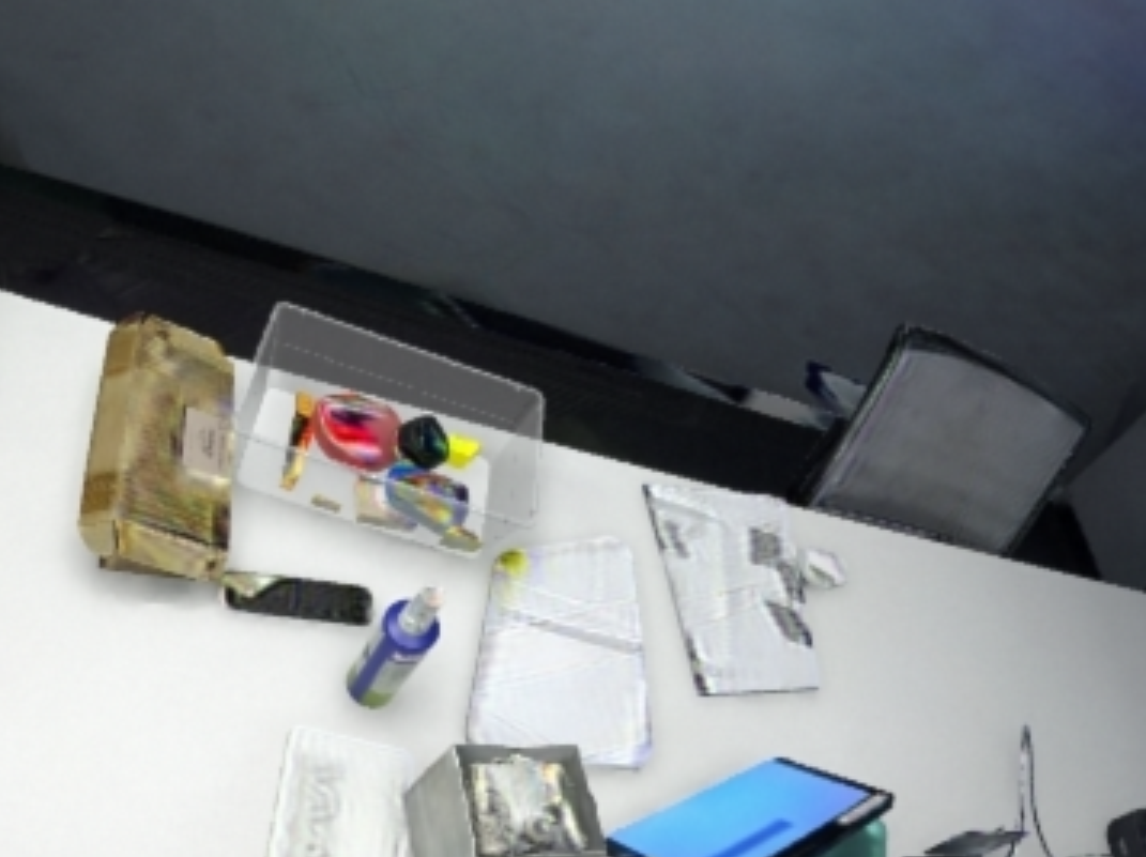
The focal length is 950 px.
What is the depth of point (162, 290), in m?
2.156
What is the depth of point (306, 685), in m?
0.857
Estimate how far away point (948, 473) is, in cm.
136.0
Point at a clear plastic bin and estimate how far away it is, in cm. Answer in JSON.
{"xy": [332, 345], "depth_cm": 106.6}
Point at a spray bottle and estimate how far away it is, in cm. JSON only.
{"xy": [377, 688], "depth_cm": 83.0}
